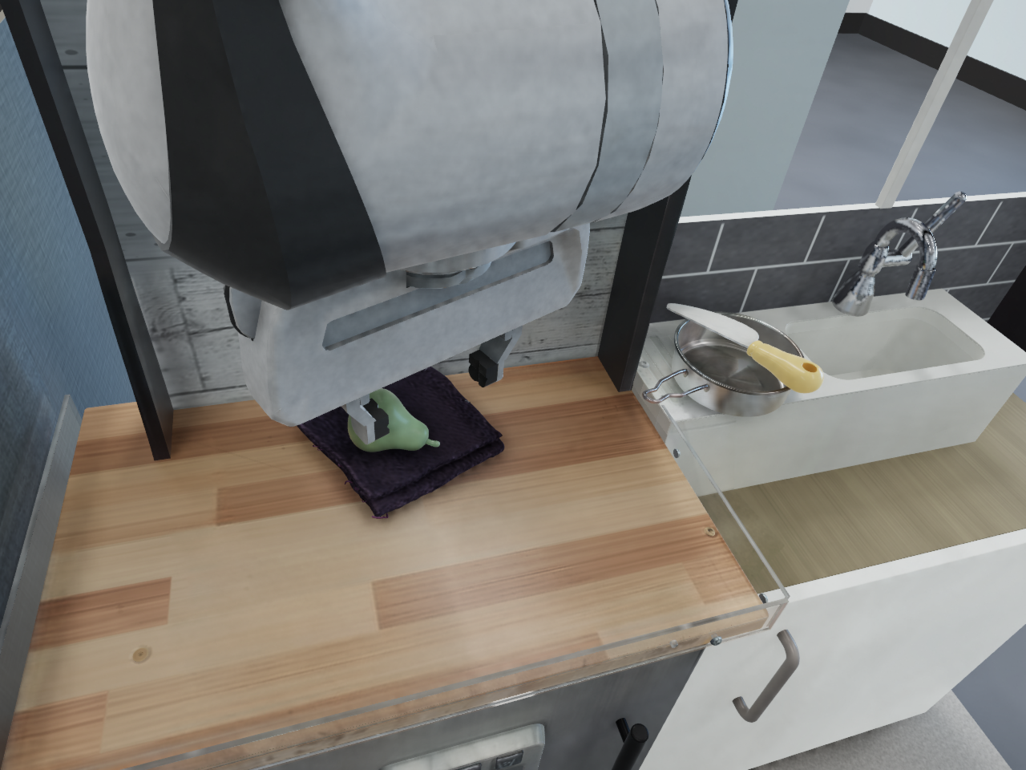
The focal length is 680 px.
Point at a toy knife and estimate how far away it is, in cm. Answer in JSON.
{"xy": [796, 367], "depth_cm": 46.0}
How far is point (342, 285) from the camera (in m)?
0.179
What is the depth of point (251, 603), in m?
0.373
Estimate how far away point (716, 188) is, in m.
1.167
